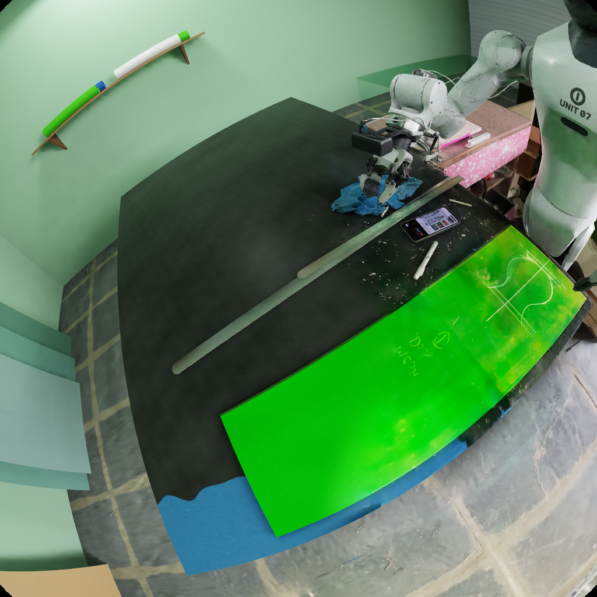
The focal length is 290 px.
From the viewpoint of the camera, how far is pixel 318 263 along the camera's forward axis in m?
0.744

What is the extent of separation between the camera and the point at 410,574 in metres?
0.781

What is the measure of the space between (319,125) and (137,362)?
4.023 feet

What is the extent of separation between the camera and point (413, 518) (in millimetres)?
936

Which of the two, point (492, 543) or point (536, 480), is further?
point (536, 480)

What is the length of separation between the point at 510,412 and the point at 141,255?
5.917ft

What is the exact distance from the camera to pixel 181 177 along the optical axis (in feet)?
4.153

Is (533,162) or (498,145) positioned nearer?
(498,145)

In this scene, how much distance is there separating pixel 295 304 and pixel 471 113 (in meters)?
1.318

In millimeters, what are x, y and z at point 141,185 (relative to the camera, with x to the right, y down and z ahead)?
(-912, -657, 1399)

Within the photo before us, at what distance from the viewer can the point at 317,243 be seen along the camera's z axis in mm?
786

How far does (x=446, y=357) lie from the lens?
1.735 ft

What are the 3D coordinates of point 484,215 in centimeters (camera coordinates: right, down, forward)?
(53.9, -24.0, 67.9)

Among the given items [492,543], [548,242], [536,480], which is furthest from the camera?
[536,480]

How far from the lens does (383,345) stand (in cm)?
58.3

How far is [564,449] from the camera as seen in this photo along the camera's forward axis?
822 millimetres

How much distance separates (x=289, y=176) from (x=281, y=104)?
0.852m
